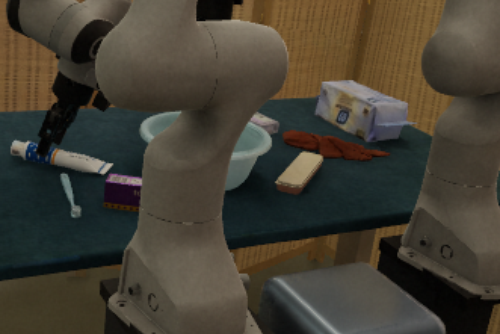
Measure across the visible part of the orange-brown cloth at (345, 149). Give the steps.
Real span: about 22.8 cm
Edge pixels: (284, 140), (385, 156)
Span in the image = sqrt((385 - 284)^2 + (156 - 140)^2) = 102 px
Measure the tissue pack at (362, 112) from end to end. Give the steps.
Real span: about 22.2 cm
Edge pixels: (320, 95), (401, 128)
Span in the image = sqrt((401 - 320)^2 + (128 - 95)^2) = 87 px
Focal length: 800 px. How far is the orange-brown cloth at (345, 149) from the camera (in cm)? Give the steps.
Distance from the camera = focal length * real span / span in the image = 800 * 22.8 / 102 = 178.8 cm
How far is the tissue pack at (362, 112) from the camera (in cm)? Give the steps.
Distance from the camera = focal length * real span / span in the image = 800 * 22.2 / 87 = 204.1 cm
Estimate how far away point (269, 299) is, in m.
1.174
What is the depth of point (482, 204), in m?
1.247
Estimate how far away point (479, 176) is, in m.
1.234
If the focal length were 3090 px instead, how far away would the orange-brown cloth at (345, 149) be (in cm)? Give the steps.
Distance from the camera = focal length * real span / span in the image = 3090 * 22.8 / 102 = 690.7 cm
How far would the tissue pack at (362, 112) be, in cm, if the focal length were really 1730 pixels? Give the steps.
Distance from the camera = focal length * real span / span in the image = 1730 * 22.2 / 87 = 441.4 cm
